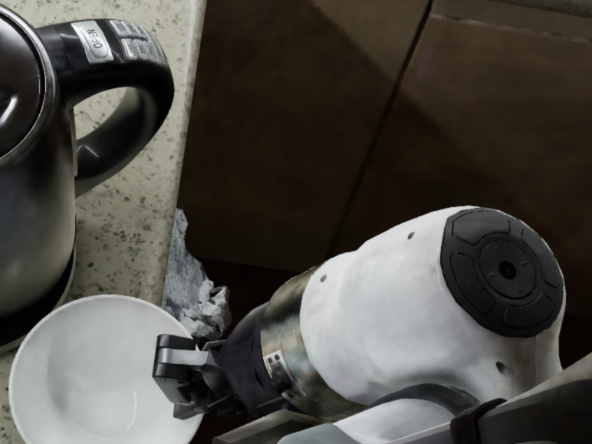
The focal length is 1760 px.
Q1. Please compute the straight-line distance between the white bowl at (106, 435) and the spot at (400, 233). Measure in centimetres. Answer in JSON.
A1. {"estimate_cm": 36.6}

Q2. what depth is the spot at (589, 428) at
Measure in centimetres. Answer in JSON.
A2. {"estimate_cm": 71.3}

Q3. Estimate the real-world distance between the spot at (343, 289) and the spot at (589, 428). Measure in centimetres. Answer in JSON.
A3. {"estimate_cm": 22.7}

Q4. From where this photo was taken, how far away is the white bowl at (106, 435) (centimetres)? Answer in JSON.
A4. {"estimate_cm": 117.8}

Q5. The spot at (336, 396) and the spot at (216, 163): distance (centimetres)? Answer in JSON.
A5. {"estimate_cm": 87.5}

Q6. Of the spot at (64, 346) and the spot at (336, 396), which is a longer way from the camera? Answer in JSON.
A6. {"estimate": "spot at (64, 346)"}

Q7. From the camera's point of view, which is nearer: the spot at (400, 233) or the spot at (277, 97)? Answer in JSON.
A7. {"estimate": "spot at (400, 233)"}

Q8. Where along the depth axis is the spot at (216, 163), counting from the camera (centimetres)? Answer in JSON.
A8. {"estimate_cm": 181.0}

